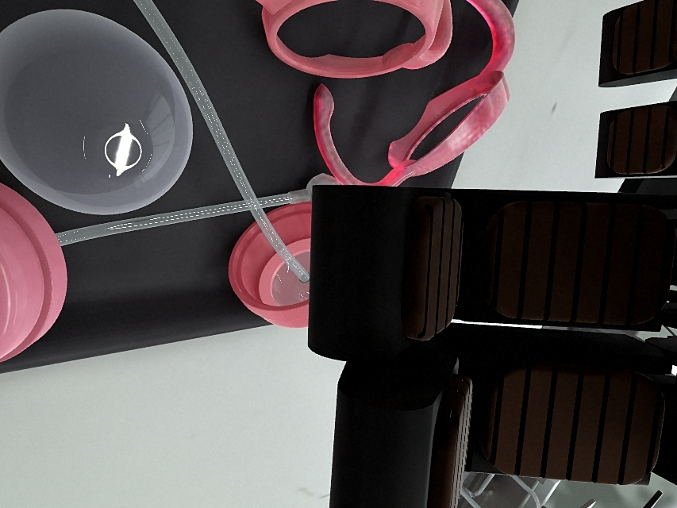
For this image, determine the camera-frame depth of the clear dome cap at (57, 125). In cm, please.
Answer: 10.5 cm, roughly.
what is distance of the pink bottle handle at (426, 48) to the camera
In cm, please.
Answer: I'd estimate 16.6 cm.
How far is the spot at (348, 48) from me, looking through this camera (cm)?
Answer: 19.8 cm from the camera.
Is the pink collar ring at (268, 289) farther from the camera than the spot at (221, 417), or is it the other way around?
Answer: The spot at (221, 417) lies farther out.
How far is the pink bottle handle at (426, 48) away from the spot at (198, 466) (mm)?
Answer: Roughly 263 mm.
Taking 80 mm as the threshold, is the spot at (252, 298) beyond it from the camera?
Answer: Yes.
